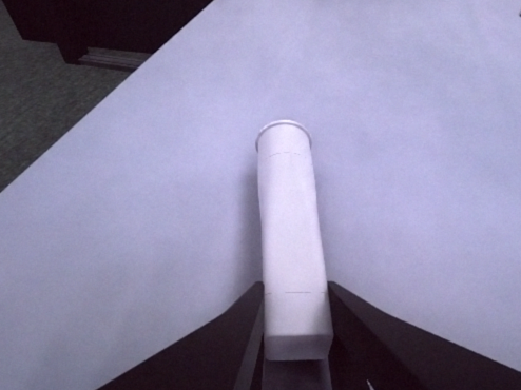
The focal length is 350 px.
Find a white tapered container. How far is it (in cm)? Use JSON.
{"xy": [278, 175], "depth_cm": 12.8}
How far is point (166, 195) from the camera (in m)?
0.16
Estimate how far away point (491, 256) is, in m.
0.13
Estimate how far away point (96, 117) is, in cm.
20.4
